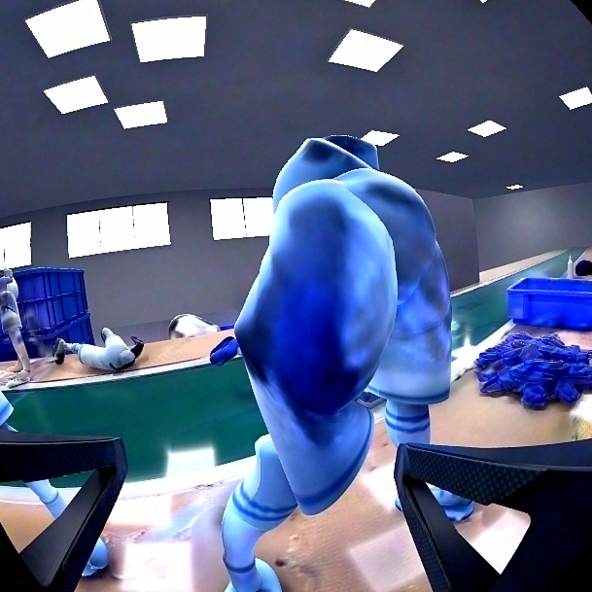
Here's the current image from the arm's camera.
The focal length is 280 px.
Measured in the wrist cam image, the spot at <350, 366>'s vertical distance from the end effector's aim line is 3.5 cm up.
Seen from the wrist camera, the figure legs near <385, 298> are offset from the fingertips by 4.3 cm to the right.
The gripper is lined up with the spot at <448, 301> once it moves 10.6 cm to the right and 5.5 cm up.
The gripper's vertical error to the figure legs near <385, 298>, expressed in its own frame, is 5.6 cm up.
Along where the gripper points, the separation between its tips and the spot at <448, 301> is 6.6 cm.
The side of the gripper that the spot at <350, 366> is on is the right.
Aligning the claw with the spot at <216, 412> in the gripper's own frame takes 10.8 cm to the left and 14.1 cm down.
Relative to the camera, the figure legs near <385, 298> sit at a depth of 9.0 cm.
